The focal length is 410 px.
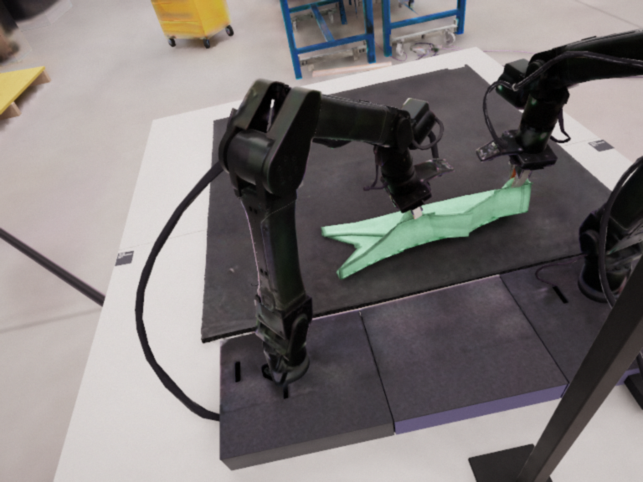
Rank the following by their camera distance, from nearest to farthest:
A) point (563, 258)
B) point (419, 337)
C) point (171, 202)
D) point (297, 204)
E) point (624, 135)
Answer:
point (419, 337)
point (563, 258)
point (297, 204)
point (171, 202)
point (624, 135)

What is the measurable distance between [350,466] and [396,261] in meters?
0.423

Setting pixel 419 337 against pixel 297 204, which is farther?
pixel 297 204

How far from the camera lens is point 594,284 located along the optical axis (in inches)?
27.24

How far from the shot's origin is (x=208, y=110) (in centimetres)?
165.5

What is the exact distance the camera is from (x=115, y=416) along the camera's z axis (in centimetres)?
75.6

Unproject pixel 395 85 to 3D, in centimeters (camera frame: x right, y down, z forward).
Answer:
(27.5, -57.6, 151.9)

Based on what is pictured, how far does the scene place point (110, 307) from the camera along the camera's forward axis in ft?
3.133

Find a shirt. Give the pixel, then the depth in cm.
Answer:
(401,232), 86.1 cm

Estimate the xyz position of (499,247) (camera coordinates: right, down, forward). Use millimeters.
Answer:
(385, 14, 885)

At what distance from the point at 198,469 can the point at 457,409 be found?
1.394 feet

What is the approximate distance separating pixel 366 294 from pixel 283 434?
32.7cm

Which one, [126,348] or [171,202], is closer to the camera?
[126,348]

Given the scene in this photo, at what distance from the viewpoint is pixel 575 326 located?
26.84 inches

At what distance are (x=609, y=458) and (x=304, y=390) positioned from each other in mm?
456

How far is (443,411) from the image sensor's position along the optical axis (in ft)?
2.035

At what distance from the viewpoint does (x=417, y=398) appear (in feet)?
2.092

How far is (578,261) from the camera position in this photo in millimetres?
775
